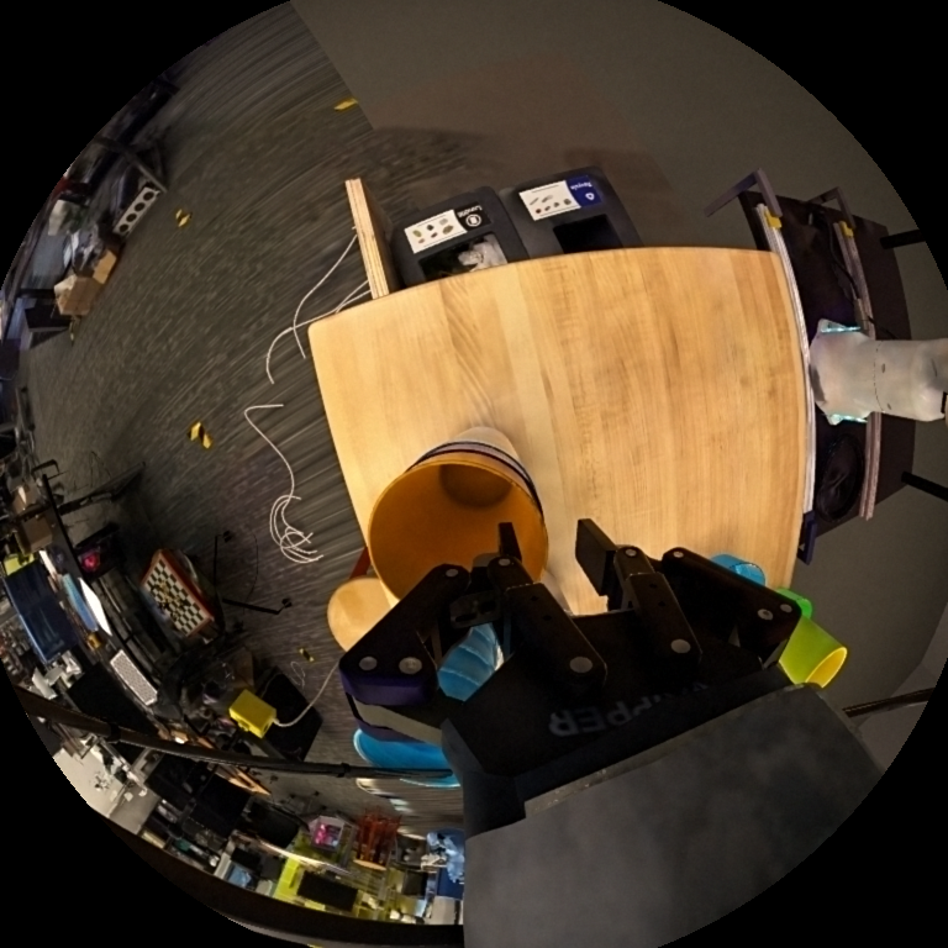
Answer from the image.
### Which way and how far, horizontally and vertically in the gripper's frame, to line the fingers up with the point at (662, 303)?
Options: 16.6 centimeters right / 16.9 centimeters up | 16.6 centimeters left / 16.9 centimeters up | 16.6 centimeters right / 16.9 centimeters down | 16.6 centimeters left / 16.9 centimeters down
16.6 centimeters right / 16.9 centimeters up

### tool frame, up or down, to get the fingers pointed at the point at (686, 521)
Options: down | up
down

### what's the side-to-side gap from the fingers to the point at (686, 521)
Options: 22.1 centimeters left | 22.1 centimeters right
22.1 centimeters right

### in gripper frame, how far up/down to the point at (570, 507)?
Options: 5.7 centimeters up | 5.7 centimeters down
5.7 centimeters down

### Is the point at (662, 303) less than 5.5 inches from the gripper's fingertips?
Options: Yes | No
No

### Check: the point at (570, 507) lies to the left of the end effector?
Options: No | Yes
No

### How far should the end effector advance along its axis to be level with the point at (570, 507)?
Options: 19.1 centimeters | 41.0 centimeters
19.1 centimeters

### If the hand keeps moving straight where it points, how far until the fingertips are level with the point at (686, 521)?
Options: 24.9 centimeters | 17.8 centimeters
17.8 centimeters

